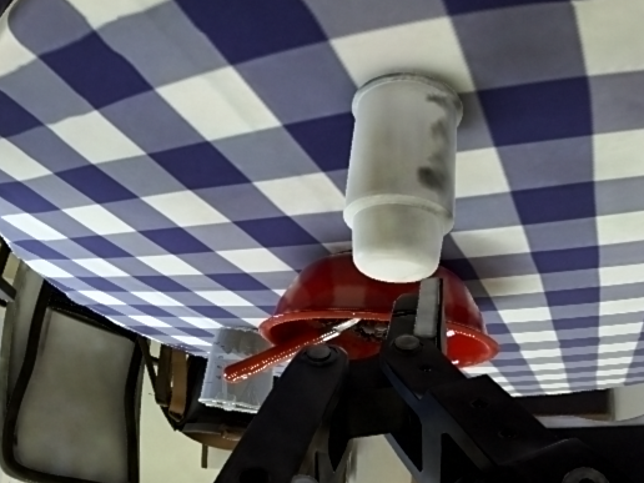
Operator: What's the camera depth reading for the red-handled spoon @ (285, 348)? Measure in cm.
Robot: 39.5 centimeters.
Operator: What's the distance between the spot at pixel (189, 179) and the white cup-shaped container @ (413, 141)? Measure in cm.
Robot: 15.8 centimeters.
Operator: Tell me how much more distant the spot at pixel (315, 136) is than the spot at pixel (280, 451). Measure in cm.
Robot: 15.8 centimeters.
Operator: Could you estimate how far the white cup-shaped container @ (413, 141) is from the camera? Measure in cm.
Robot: 18.6 centimeters.
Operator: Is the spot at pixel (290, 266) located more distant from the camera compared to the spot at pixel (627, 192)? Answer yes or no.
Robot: Yes.
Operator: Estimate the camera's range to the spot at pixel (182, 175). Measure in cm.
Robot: 29.9 centimeters.
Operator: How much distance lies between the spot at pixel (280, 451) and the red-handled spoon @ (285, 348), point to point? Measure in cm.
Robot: 31.0 centimeters.
